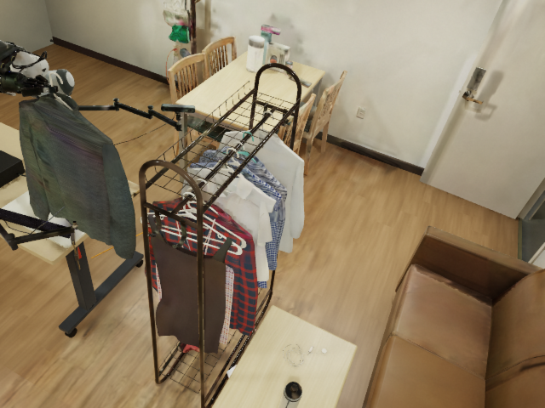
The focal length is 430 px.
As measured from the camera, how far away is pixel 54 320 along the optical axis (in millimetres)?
2605

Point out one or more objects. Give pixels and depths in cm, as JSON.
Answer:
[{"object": "clothes rack", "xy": [171, 214], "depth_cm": 136.7}, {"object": "dark grey garment", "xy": [85, 179], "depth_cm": 173.0}, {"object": "chair", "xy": [172, 84], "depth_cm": 335.6}]

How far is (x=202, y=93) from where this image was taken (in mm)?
3324

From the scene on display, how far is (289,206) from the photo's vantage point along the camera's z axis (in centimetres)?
214.9

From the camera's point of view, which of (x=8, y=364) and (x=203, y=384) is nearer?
(x=203, y=384)

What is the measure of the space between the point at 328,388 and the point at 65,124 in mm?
1622

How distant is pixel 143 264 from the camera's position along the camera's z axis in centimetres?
299.7

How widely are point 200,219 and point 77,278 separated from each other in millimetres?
1396

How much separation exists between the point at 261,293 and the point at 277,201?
1317 millimetres

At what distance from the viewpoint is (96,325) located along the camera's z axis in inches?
103.02

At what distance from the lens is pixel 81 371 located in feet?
7.88

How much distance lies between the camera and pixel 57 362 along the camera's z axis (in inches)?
95.21

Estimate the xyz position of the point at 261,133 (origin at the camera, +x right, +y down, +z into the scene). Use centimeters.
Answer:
(-4.9, -32.9, 198.6)

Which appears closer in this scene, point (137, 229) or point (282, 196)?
point (282, 196)

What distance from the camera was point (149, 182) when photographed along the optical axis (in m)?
1.38

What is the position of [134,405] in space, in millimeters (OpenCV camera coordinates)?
(-738, 1086, 2301)

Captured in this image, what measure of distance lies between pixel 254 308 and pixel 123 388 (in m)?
1.07

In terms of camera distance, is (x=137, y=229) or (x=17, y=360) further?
(x=137, y=229)
